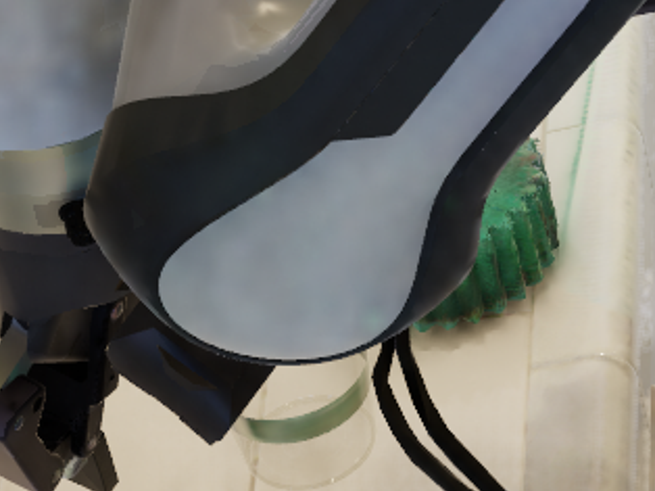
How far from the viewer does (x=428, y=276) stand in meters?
0.95

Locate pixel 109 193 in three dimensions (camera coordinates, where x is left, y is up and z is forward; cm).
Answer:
(5.5, 1.3, 94.3)

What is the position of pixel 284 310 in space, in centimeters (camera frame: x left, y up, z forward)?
(1.1, -1.6, 94.5)

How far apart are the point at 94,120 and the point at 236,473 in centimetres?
49.9

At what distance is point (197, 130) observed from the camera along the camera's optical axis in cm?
92.2

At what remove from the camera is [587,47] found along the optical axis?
0.88m

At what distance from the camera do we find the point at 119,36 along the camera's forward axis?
3.372ft

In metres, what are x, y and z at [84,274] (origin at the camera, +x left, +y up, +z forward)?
(0.073, -0.009, 1.119)

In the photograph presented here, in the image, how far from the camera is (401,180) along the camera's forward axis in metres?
0.92

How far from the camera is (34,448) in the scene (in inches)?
45.96

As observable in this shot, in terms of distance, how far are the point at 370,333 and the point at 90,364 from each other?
0.771 feet

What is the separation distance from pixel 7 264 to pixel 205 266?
0.644 ft

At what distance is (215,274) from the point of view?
937 millimetres

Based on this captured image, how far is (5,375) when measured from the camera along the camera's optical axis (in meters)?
1.15

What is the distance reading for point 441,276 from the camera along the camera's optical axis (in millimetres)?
951
